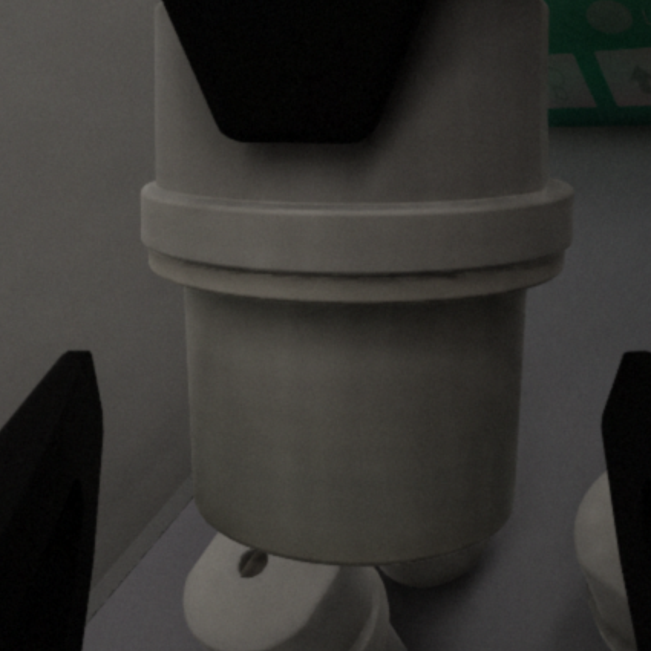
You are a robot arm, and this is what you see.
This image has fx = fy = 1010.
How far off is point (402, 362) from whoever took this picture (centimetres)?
I'd estimate 10.4 cm.
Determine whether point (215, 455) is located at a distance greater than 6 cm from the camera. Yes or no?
yes
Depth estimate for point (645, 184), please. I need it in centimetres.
Close to 40.8 cm.
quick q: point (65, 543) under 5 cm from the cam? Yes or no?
no
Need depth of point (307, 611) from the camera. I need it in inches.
It's 9.8 in away.
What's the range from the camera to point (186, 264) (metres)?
Its depth is about 0.105 m.
